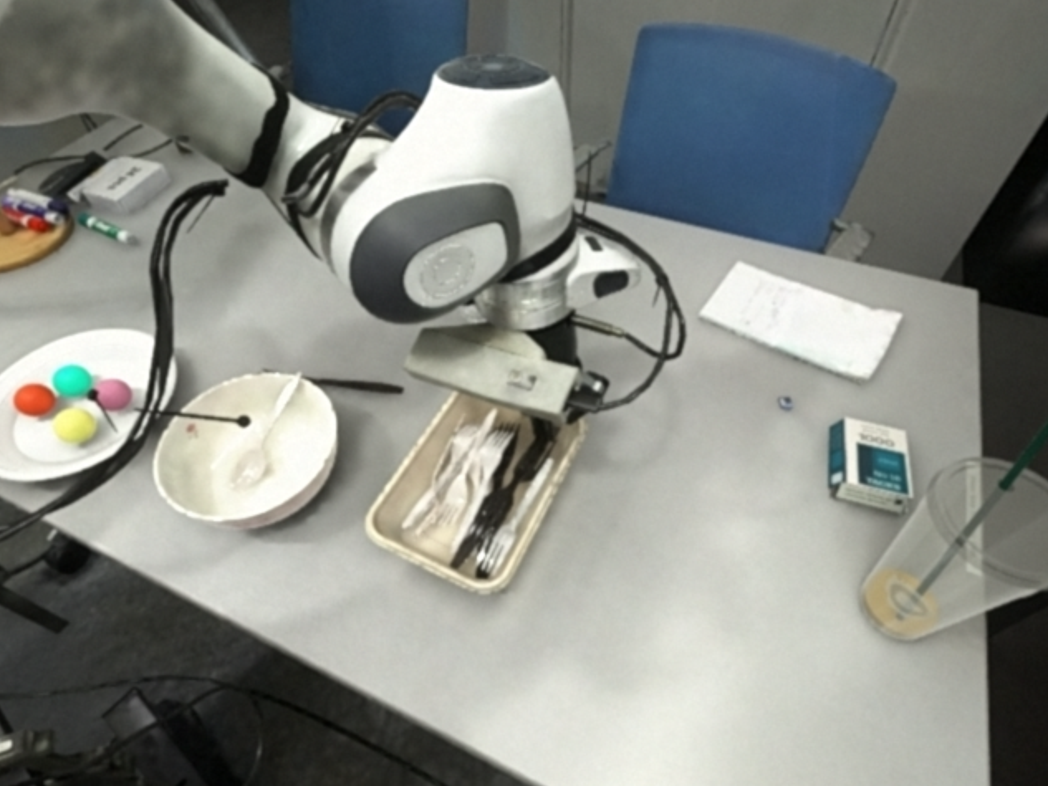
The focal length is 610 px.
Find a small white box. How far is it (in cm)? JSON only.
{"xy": [129, 176], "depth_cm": 100.9}
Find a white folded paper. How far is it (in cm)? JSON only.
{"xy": [833, 341], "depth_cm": 76.0}
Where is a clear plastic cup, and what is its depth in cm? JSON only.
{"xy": [937, 599], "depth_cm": 46.1}
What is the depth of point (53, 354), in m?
0.764
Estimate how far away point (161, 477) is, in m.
0.587
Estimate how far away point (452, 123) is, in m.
0.344
